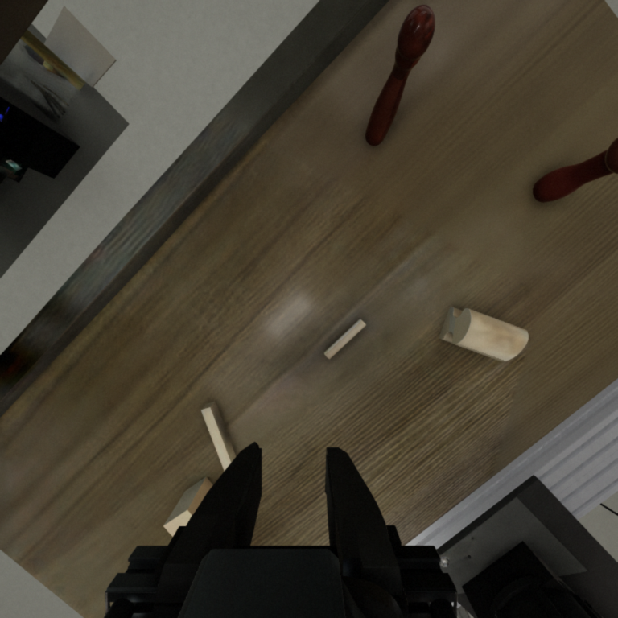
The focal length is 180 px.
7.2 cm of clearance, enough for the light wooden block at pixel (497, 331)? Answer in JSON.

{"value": true}

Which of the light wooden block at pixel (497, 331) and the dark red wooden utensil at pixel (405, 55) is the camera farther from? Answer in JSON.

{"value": "light wooden block"}

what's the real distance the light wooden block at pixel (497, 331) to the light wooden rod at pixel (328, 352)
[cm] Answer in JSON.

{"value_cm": 13.9}

